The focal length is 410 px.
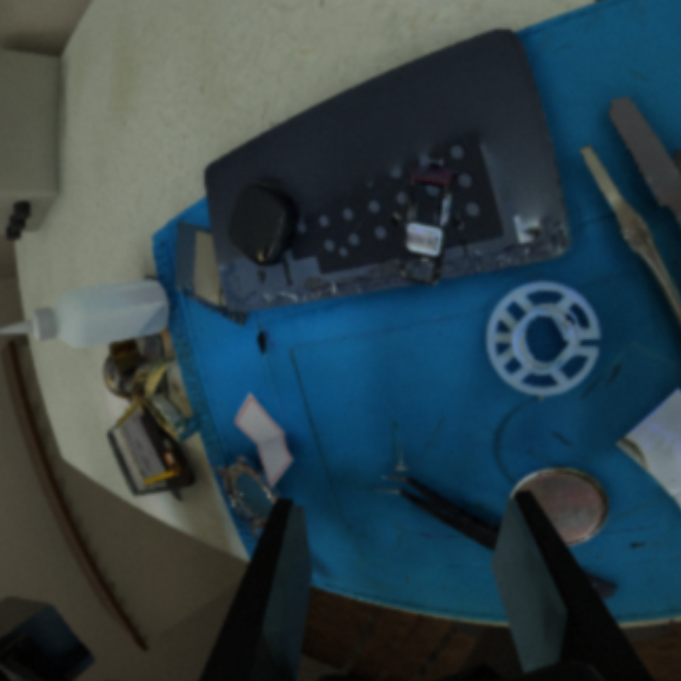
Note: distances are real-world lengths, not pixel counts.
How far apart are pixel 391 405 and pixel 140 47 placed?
0.310 m

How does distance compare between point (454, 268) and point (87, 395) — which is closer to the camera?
point (454, 268)

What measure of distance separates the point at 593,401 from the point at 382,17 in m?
0.164

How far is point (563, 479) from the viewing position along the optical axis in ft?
0.412

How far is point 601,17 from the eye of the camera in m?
0.079

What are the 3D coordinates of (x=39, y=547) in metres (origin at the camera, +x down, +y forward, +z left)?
(0.955, 1.284, 1.286)

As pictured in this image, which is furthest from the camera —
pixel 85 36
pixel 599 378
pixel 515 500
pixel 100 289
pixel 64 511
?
pixel 64 511

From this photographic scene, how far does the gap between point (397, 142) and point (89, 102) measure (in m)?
0.354

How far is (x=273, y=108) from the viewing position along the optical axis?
0.546ft

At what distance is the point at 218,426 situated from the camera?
9.50 inches

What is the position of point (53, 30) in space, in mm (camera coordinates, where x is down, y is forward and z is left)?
(-367, 319, 385)

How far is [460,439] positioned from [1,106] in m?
0.543

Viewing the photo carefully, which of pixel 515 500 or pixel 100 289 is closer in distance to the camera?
pixel 515 500

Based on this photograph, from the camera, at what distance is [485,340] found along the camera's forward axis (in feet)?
0.438

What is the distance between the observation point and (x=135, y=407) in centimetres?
28.8

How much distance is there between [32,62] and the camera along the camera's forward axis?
0.316 metres

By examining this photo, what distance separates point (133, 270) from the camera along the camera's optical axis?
0.903 feet
